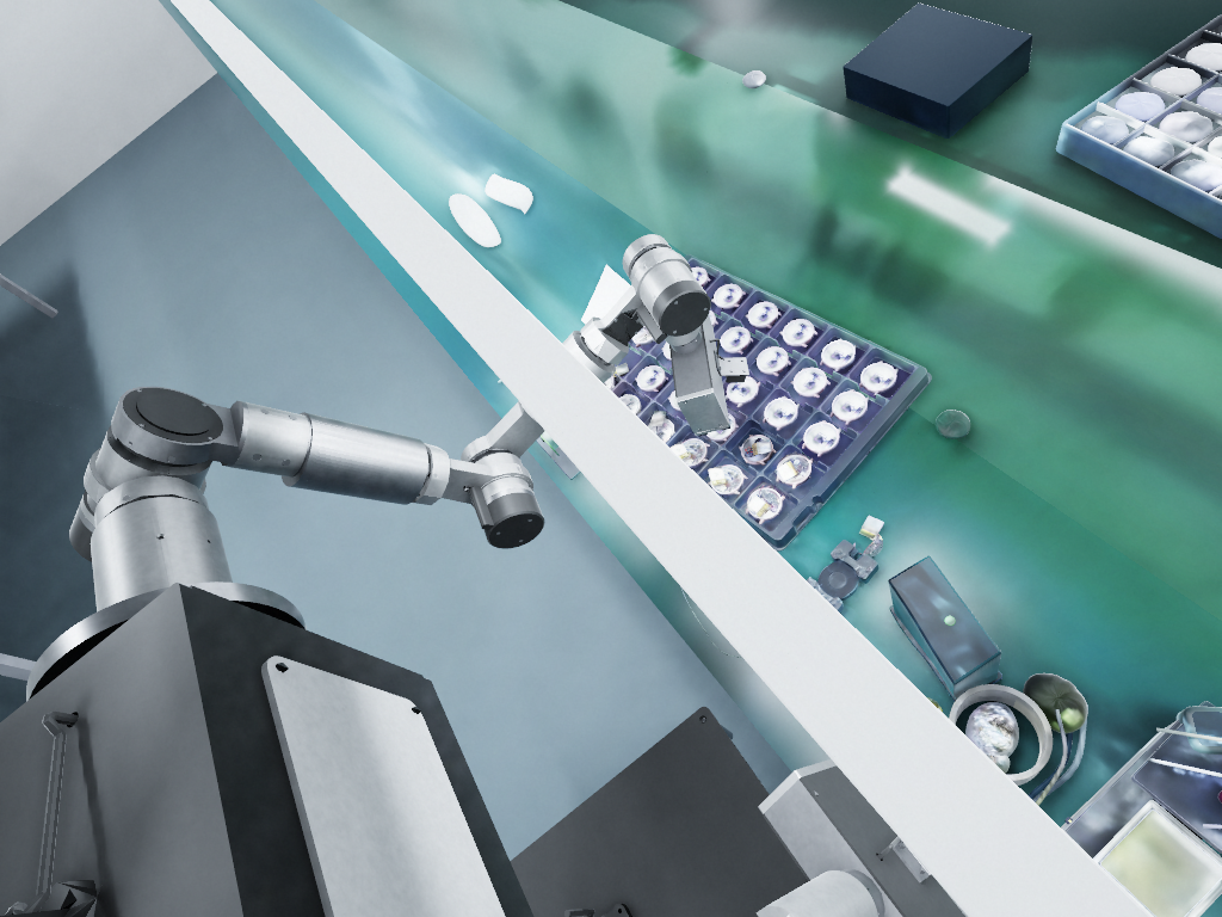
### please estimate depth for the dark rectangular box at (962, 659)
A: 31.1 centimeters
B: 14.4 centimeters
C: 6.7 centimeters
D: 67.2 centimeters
D

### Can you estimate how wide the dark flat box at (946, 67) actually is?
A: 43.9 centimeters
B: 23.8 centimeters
B

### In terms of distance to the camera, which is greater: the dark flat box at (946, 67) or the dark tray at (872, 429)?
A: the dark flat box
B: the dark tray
A

